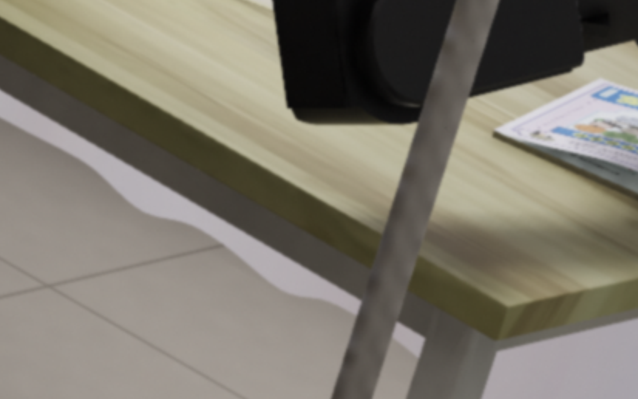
- What is the distance between the camera and the spot at 436,361? A rough figure will do.
- The camera is 9 feet from the spot at 436,361.
- Give me the depth of the spot at 128,78. A rough figure will do.
- I'd estimate 9 feet.
- Using depth, how far is the spot at 187,238 from the spot at 436,361? A rough figure will do.
- About 6 feet apart.
- Work out which of the spot at 187,238 and the spot at 609,161 is closer to the camera.
- Going with the spot at 609,161.
- Which of these two is further from the camera: the spot at 113,257, the spot at 302,70?
- The spot at 113,257, by depth.
- What's the z-distance of the spot at 360,323 from the camera? A rough figure will do.
- I'd estimate 7 feet.
- Work out how far the spot at 302,70 is from the spot at 113,257. A rough figure will do.
- 6 feet or so.
- Kindly provide the distance between the spot at 609,161 and the spot at 128,78. A rough figure will do.
- Looks like 1 foot.
